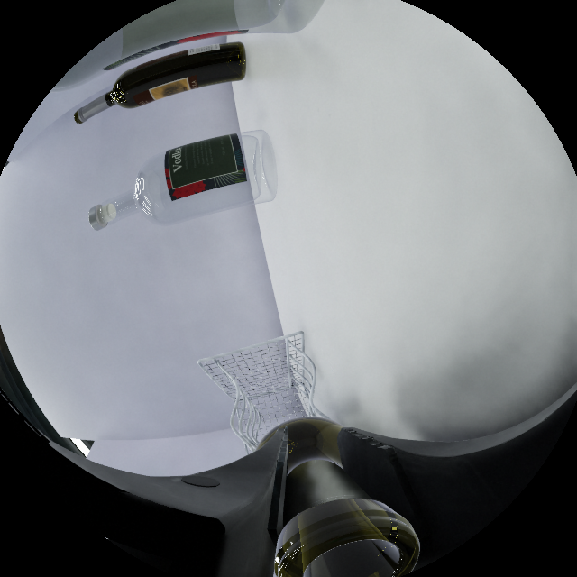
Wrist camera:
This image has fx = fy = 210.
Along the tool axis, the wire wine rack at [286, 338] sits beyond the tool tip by 18.2 cm.
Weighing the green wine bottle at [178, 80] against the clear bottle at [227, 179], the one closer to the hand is the clear bottle.
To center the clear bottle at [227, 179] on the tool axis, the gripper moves 7.4 cm to the left and 14.2 cm up.
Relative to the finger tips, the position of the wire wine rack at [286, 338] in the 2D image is higher.
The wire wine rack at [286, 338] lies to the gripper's left.
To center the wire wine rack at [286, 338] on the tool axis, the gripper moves 1.6 cm to the left and 4.8 cm down.
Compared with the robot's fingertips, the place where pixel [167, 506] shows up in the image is lower.
